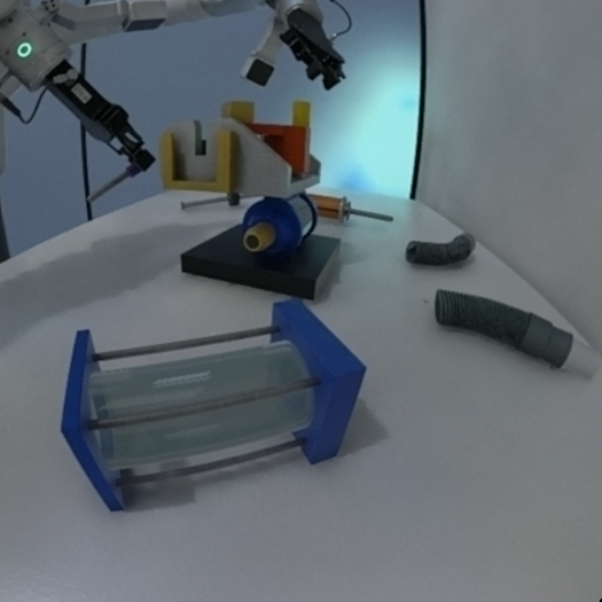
Q: Depth reading at the mechanical component near (292, 255) in metres? Number only.
A: 0.257
Q: Find the distance between the orange cylinder near (329, 211) and the camera. Give it in metres. Number only.
A: 0.436
Q: Tell me the distance from the camera to the dark grey ribbed pipe near (414, 252). Give it in metres. Number only.
A: 0.331
Q: From this vantage point, how far off is the spot at (63, 86) in metres? Number only.
A: 0.182
Q: Estimate depth: the spot at (178, 256). Give it in metres. Number only.
A: 0.284
Q: Relative to the spot at (456, 510), how far back does the spot at (484, 98) sit in metres? Number only.
A: 0.335
Q: farther from camera: the spot at (432, 344) than the spot at (523, 510)?
A: Yes.
